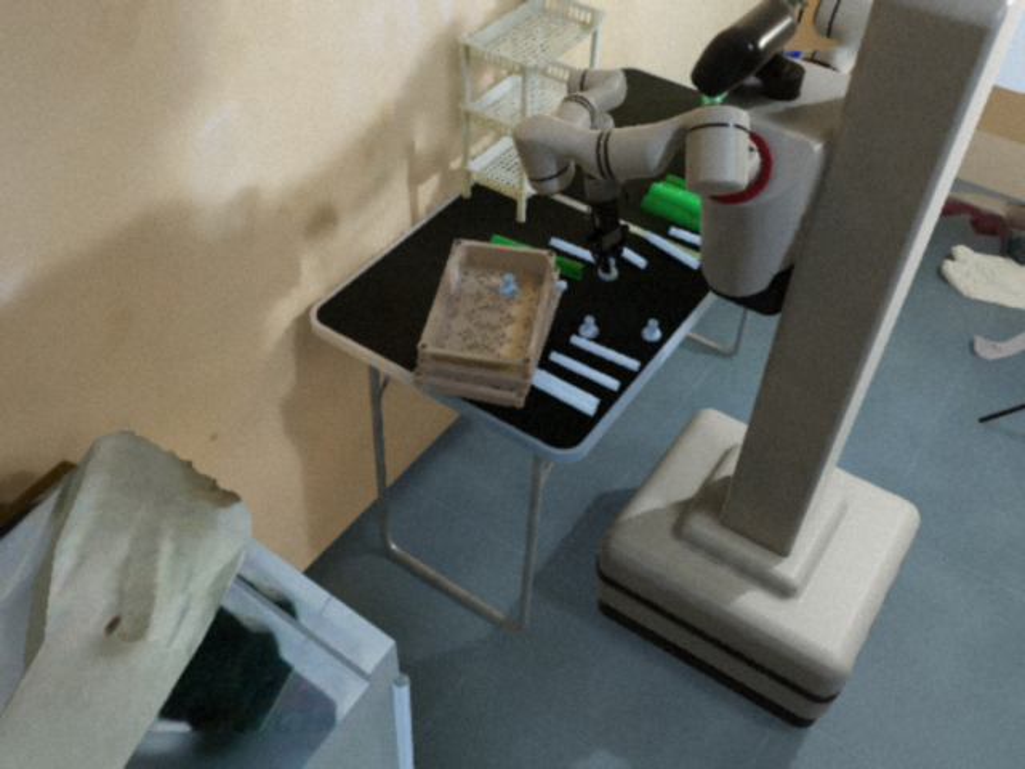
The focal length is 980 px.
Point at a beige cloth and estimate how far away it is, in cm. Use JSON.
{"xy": [80, 684], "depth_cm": 111.4}
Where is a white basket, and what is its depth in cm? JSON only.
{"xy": [498, 28], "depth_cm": 194.8}
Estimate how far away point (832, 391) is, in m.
1.63
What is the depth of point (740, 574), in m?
1.97
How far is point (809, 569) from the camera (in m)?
1.97
